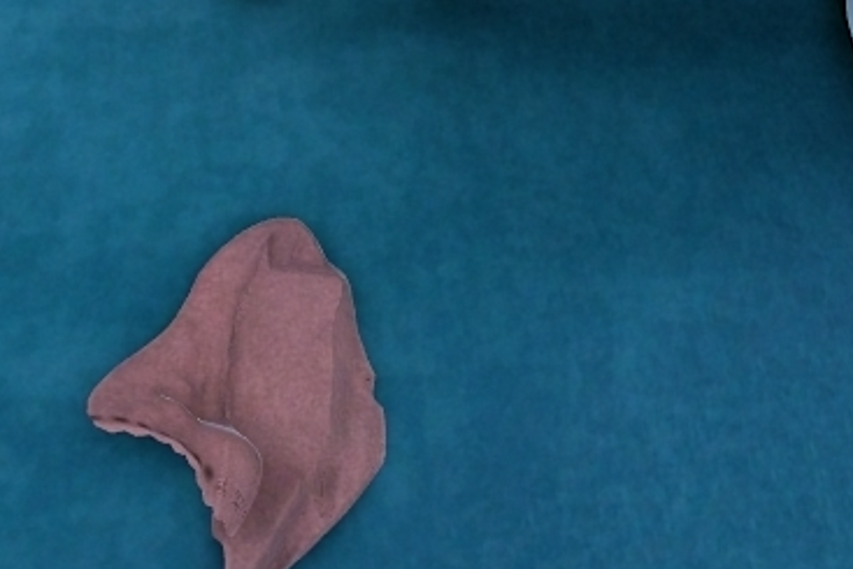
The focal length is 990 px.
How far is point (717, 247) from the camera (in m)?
0.585
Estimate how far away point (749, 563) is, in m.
0.544
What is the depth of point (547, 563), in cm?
52.5
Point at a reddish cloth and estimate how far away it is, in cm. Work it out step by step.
Location: (266, 368)
Edges: (181, 306), (339, 517)
Apparent size = √((339 - 181)² + (517 - 306)²) = 264 px
True size ≈ 13.5 cm
Distance from the camera = focal length · true size / apparent size = 990 · 13.5 / 264 = 50.6 cm
